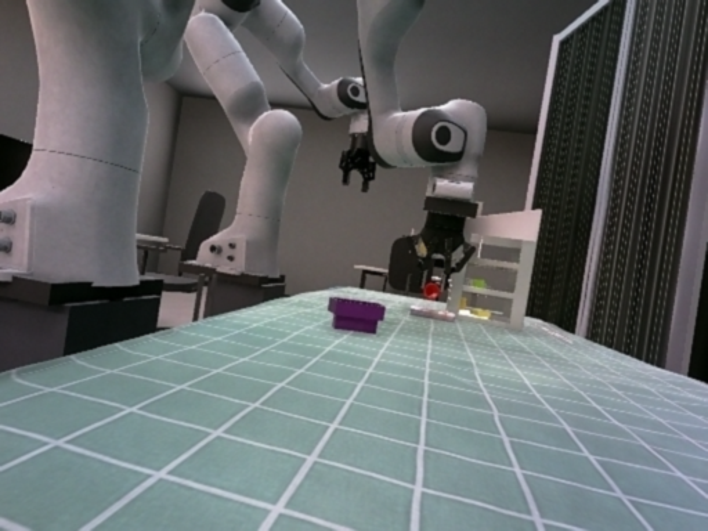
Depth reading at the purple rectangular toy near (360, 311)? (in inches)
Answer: 18.7
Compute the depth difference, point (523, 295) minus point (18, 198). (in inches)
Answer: 13.8
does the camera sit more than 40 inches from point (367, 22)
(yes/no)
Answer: No.
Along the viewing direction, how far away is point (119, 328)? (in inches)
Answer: 18.5
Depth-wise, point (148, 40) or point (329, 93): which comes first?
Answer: point (148, 40)
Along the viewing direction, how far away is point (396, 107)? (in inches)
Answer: 28.9
